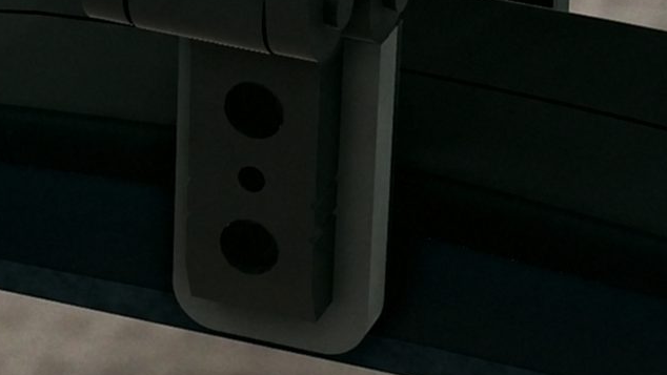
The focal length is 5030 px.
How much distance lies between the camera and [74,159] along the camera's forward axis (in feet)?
1.780

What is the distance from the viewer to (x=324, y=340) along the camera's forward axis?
0.531 m

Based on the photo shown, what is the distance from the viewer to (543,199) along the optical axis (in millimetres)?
529

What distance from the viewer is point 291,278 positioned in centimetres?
52.1

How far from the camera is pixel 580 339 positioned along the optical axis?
528 millimetres

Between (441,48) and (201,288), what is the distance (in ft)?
0.158

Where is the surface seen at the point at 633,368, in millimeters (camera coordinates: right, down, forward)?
(31, 19, 527)

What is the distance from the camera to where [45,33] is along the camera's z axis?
1.843 feet

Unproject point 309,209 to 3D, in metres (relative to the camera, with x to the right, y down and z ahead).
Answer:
(-0.002, 0.002, 0.516)

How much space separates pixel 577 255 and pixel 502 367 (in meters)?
0.015

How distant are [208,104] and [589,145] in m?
0.048

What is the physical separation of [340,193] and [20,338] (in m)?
0.115

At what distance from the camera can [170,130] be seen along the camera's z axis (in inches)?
21.27

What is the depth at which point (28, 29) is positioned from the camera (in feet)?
1.846

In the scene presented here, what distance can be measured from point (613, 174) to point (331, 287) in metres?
0.033

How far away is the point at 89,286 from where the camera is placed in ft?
1.792

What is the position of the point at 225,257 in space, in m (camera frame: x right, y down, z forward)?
(-0.011, 0.007, 0.522)
